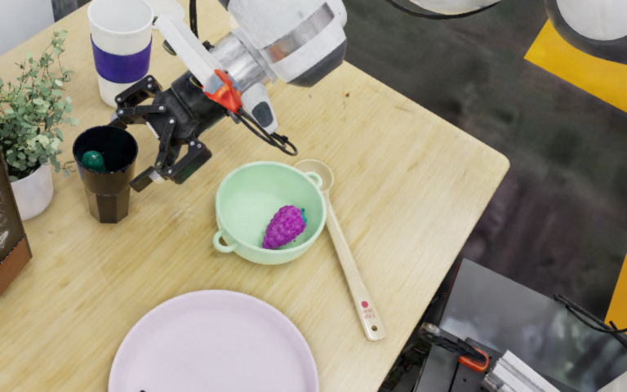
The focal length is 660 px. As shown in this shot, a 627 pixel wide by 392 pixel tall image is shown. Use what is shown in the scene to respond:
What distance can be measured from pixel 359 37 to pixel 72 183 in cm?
180.3

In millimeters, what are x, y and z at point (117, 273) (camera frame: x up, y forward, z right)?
(-102, 863, -255)

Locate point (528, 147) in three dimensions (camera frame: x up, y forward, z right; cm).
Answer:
(17.5, 237.8, 77.3)

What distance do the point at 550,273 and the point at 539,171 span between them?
16.41 inches

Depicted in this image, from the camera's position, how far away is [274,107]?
1099 mm

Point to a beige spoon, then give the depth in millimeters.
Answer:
[340,242], 941 millimeters

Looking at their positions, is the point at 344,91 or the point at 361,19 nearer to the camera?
the point at 344,91

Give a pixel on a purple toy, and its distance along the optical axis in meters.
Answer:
[293,220], 0.921 meters

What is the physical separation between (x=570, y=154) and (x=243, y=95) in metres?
1.880

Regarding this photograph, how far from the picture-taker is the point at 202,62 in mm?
740

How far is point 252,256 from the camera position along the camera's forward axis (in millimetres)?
883

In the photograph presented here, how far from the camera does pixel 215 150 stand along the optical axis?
1.019 metres

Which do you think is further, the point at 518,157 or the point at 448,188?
the point at 518,157

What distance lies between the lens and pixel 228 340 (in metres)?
0.837

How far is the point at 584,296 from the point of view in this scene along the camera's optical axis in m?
2.030

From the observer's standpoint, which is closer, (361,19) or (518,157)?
(518,157)

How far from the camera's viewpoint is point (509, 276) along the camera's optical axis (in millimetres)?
2018

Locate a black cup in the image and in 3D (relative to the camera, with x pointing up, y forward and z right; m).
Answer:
(104, 198), at (-0.004, 0.850, -0.268)

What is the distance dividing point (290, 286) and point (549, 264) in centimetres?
140.7

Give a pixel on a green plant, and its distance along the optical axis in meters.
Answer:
(28, 185), 0.829 meters

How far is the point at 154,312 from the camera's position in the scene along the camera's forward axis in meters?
0.819
